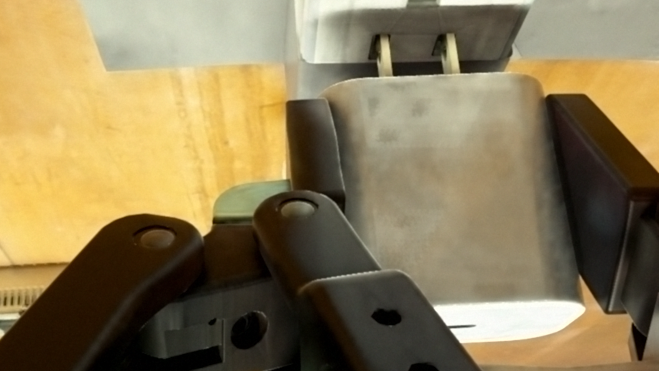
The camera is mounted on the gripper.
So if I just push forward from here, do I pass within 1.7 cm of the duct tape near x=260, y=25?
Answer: No
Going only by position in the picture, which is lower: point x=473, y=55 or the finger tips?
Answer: The finger tips
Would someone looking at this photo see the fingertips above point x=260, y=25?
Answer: No
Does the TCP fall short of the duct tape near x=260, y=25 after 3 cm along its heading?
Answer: Yes
